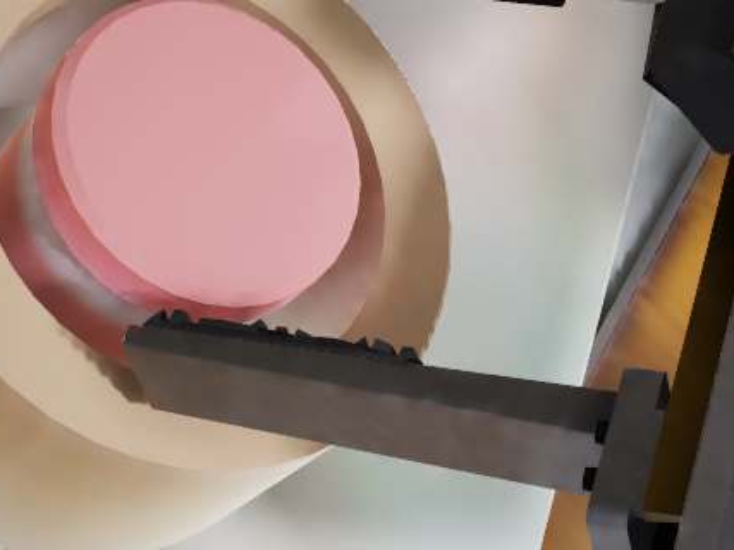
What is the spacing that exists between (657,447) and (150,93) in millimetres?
119

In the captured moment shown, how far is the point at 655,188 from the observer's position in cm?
74.8

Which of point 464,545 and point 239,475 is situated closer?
point 239,475

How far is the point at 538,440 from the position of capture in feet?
1.35

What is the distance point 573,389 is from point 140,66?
10.3 cm

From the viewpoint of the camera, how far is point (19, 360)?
0.45 m

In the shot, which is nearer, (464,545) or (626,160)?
(464,545)

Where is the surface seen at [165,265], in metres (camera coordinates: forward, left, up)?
(0.451, 0.033, 0.002)

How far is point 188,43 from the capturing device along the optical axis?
470 mm

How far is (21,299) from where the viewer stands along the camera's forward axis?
0.45 meters

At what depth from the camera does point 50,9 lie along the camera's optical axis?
48.4 centimetres

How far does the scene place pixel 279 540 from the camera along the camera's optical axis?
528 millimetres

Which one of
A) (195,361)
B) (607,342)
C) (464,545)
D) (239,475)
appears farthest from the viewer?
(607,342)

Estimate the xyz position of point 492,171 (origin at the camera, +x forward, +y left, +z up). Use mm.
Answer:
(586, -27, 22)

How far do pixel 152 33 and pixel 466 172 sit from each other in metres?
0.13

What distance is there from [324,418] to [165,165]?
0.189ft

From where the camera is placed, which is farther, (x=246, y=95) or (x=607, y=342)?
(x=607, y=342)

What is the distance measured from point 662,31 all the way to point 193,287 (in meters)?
0.10

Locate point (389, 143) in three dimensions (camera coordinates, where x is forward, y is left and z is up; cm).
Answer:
(49.7, -0.4, 2.4)

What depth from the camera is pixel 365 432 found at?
0.43 metres

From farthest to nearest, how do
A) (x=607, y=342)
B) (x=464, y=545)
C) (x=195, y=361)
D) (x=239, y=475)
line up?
(x=607, y=342)
(x=464, y=545)
(x=239, y=475)
(x=195, y=361)

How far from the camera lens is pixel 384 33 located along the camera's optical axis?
58.5cm

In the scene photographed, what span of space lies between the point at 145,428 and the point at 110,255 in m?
0.03
